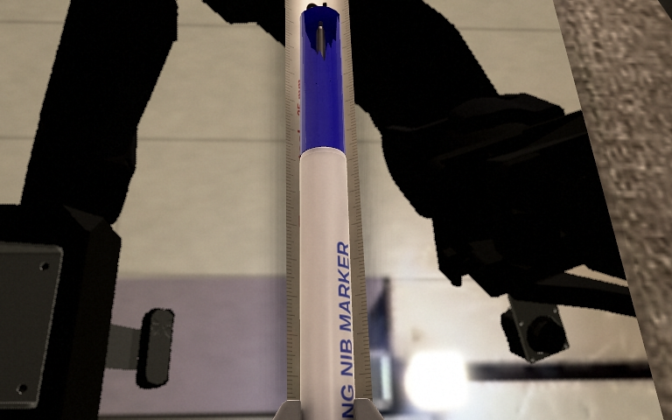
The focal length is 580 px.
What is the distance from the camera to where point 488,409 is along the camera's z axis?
148 millimetres

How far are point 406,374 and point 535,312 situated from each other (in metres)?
0.040

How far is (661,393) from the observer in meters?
0.156

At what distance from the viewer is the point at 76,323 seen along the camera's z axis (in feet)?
0.494

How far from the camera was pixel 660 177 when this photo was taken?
182mm

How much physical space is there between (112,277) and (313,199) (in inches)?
2.75

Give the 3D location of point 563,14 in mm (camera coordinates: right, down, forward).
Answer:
(81, -70, 206)

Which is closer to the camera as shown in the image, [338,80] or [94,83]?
[338,80]

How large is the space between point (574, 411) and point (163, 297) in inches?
4.41

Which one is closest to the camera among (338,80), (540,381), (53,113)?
(338,80)

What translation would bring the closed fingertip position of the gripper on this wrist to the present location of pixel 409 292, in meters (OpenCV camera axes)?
(0.022, -0.017, 0.051)

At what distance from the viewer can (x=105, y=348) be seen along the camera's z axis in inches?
5.85

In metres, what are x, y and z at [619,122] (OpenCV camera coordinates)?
(0.093, -0.029, 0.189)

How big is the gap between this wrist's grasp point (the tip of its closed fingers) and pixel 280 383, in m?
0.042

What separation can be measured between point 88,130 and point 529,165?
0.439ft

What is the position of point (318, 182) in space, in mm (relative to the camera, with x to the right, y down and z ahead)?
(-4, -6, 120)

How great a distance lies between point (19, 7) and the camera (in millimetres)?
188

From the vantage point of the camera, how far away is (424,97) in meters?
0.184

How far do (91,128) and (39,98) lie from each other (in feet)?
0.065

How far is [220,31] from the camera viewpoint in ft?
0.621

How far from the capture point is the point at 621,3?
209mm

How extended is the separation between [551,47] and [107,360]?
16.8cm

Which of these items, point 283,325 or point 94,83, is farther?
point 94,83

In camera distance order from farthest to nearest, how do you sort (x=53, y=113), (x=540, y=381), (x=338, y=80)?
1. (x=53, y=113)
2. (x=540, y=381)
3. (x=338, y=80)

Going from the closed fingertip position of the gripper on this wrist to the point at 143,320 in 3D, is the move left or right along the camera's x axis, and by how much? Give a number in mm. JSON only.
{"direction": "left", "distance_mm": 49}

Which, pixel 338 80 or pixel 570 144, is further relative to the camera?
pixel 570 144
